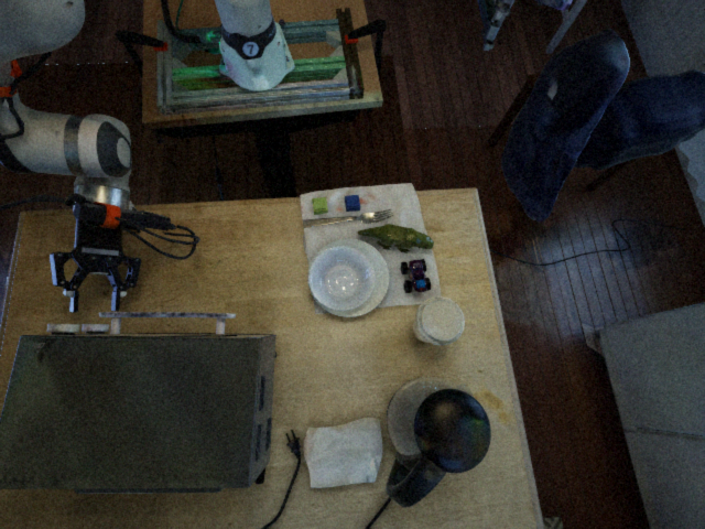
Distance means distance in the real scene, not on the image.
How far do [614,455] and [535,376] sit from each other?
16.78 inches

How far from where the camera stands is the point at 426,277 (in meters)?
0.856

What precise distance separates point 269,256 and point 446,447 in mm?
515

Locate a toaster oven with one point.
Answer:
[196, 385]

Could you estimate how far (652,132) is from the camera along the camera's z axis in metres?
1.298

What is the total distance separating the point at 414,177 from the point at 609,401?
1.323 metres

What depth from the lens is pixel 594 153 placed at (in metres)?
1.383

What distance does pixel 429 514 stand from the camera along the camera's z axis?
0.724m

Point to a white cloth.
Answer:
[353, 447]

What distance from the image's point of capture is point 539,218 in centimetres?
131.2

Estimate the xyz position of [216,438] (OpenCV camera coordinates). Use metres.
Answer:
(-0.193, 0.247, 0.556)

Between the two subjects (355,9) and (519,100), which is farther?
(519,100)

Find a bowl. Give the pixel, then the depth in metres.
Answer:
(331, 280), 0.832 metres

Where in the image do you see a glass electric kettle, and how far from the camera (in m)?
[433,440], 0.559 m

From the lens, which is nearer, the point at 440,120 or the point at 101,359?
the point at 101,359

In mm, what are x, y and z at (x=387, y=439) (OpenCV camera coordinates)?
(67, 338, 758)

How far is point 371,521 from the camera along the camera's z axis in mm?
706

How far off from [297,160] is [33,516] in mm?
1615

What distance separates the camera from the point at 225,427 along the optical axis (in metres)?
0.561

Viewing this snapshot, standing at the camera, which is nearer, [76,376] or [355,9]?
[76,376]

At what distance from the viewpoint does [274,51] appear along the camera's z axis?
2.995 ft

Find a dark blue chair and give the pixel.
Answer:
(626, 127)
